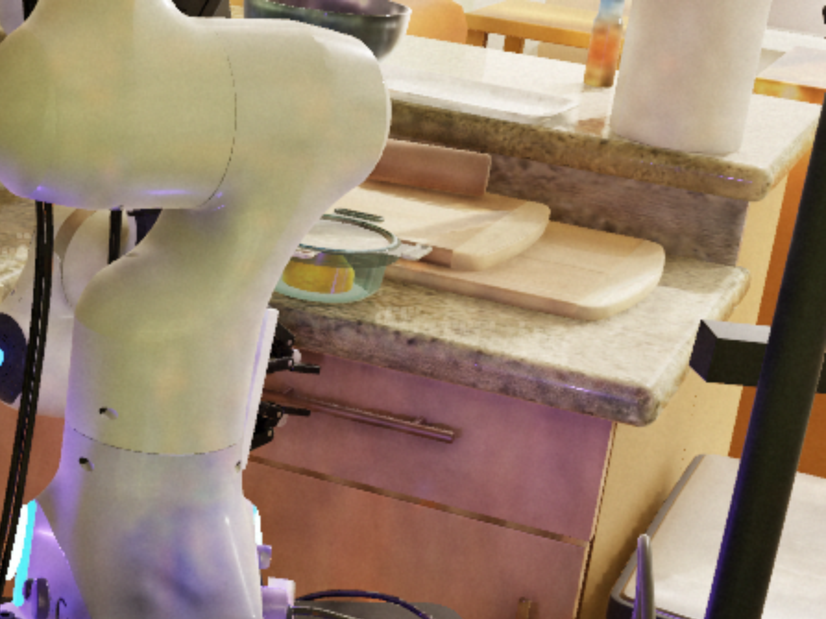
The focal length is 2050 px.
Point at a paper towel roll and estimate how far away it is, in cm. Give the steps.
Pixel: (708, 60)
Endpoints: (621, 56), (753, 81)
Apparent span = √((753 − 621)² + (81 − 56)²) = 134 px
Real span ≈ 13.8 cm
Depth = focal length × real span ÷ apparent span = 2050 × 13.8 ÷ 134 = 211.1 cm
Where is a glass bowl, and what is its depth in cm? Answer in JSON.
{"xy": [320, 281], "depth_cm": 184.8}
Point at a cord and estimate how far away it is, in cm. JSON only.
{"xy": [388, 599], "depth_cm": 150.6}
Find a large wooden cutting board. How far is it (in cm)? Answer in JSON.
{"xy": [588, 261], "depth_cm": 205.4}
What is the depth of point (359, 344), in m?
1.821
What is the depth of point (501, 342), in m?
1.807
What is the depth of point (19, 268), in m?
1.879
